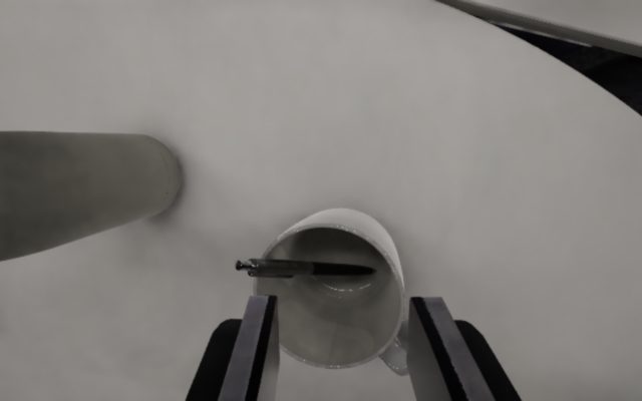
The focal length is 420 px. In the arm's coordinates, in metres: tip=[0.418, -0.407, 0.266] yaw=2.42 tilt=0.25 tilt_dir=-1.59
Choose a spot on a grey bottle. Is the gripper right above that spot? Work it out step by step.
Grey bottle: at (55, 171)
Where the gripper would land: (374, 199)
Error right in the picture ~ -0.164 m
Error up in the picture ~ 0.030 m
Picture right, in the arm's axes = (cos(yaw), sin(yaw)) = (cos(2.42), sin(2.42)) = (-0.751, 0.661)
Picture up, in the arm's axes = (-sin(yaw), cos(yaw)) = (-0.661, -0.751)
Move = error right * picture right + error up * picture up = -0.164 * (-0.751, 0.661) + 0.030 * (-0.661, -0.751) = (0.103, -0.131) m
Target = tip + move = (0.418, -0.407) + (0.103, -0.131) = (0.521, -0.538) m
Distance to move = sqrt(0.103**2 + (-0.131)**2) = 0.167 m
Lined up (within 0.02 m)? 0.167 >= 0.02, so no
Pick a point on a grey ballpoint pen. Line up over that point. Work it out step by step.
Grey ballpoint pen: at (254, 268)
Where the gripper would land: (374, 199)
Error right in the picture ~ -0.062 m
Error up in the picture ~ -0.024 m
Picture right, in the arm's axes = (cos(yaw), sin(yaw)) = (cos(2.42), sin(2.42)) = (-0.751, 0.661)
Picture up, in the arm's axes = (-sin(yaw), cos(yaw)) = (-0.661, -0.751)
Move = error right * picture right + error up * picture up = -0.062 * (-0.751, 0.661) + (-0.024) * (-0.661, -0.751) = (0.062, -0.023) m
Target = tip + move = (0.418, -0.407) + (0.062, -0.023) = (0.480, -0.430) m
Distance to move = sqrt(0.062**2 + (-0.023)**2) = 0.066 m
Lined up before moving (within 0.02 m)? 0.066 >= 0.02, so no
